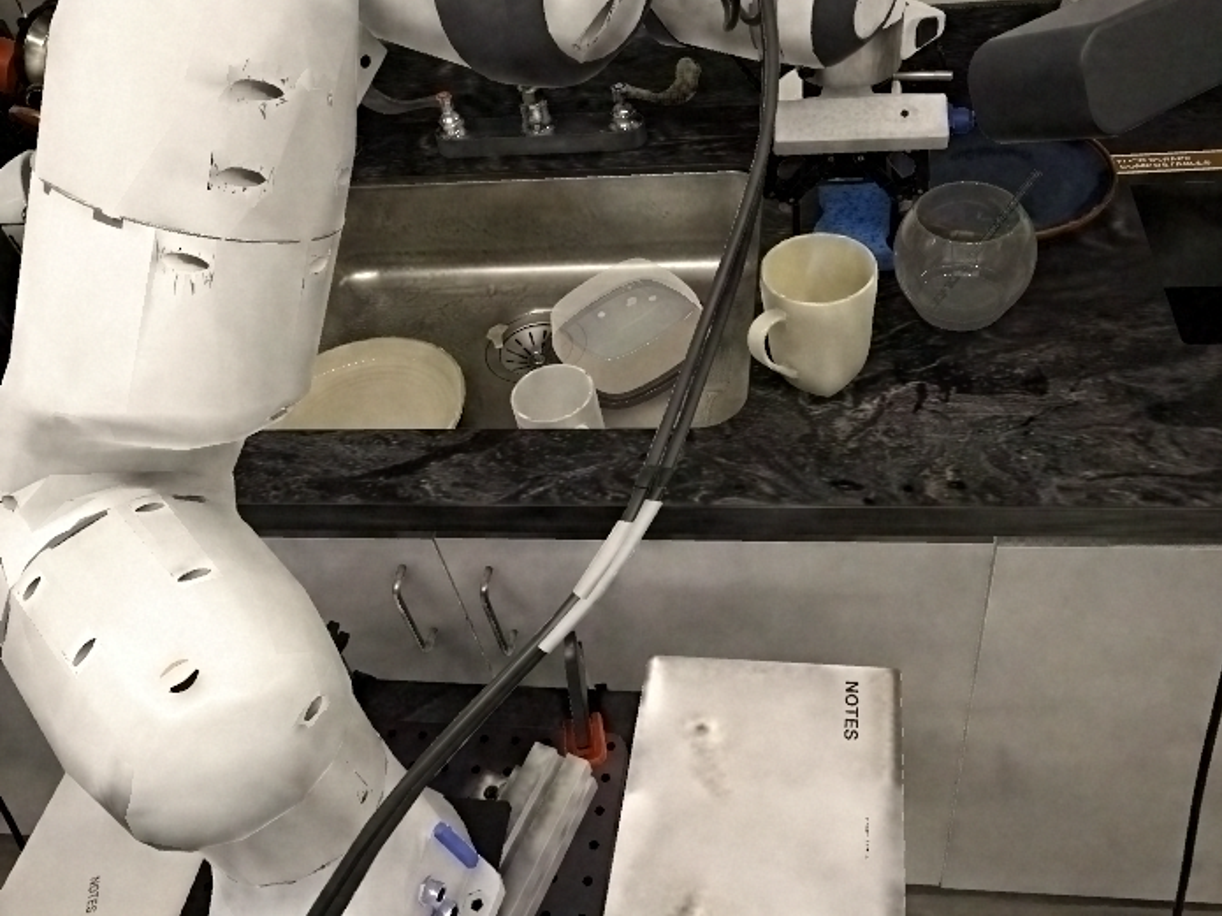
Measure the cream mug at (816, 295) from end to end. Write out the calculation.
Physical span ~ 13.1 cm
Edges: (800, 389), (828, 233)
Apparent span = sqrt((828 - 800)**2 + (389 - 233)**2) = 158 px
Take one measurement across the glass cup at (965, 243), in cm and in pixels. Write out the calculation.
Physical span ~ 13.0 cm
Edges: (965, 181), (965, 330)
Apparent span = 330 - 181 = 149 px
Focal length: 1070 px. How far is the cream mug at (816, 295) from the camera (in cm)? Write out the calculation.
Distance from the camera = focal length * physical span / apparent span = 1070 * 13.1 / 158 = 88.7 cm
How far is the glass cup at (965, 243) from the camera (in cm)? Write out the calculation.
Distance from the camera = focal length * physical span / apparent span = 1070 * 13.0 / 149 = 93.4 cm
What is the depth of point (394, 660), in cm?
107.2
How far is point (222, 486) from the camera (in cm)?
50.4
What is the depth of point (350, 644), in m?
1.058
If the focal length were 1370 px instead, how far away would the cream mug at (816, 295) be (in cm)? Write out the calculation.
Distance from the camera = focal length * physical span / apparent span = 1370 * 13.1 / 158 = 113.6 cm
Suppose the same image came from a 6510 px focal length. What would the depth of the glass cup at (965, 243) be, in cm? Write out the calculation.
Distance from the camera = focal length * physical span / apparent span = 6510 * 13.0 / 149 = 568.0 cm
